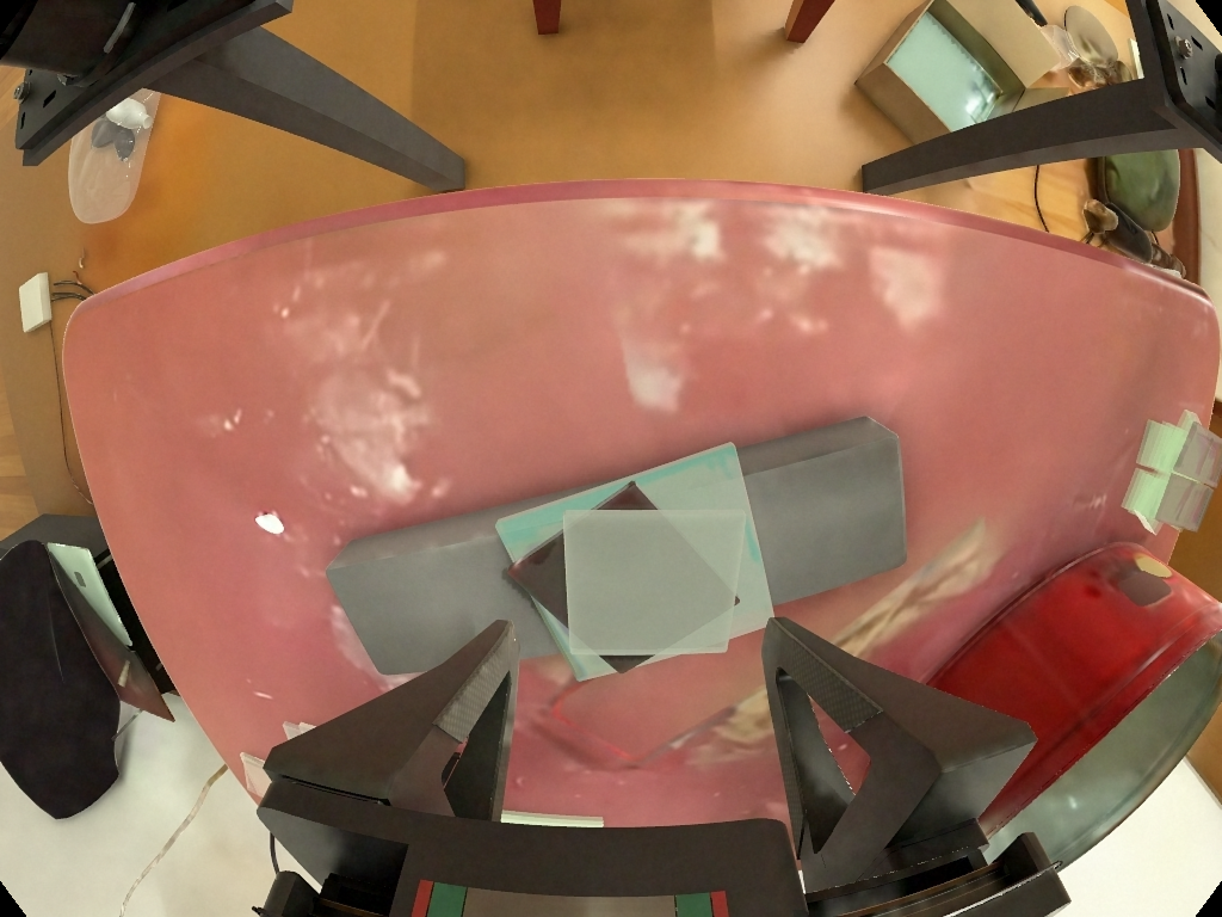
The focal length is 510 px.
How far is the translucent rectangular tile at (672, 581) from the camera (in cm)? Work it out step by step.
Actual size ≈ 5.2 cm
Opposite edges: (565, 582), (737, 581)
Size in the image = √((737 − 565)² + (582 − 581)²) = 172 px
Depth = focal length × actual size ÷ size in the image = 510 × 5.2 ÷ 172 = 15.4 cm
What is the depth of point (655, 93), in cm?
58.2
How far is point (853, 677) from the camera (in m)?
0.084
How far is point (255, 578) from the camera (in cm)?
19.2
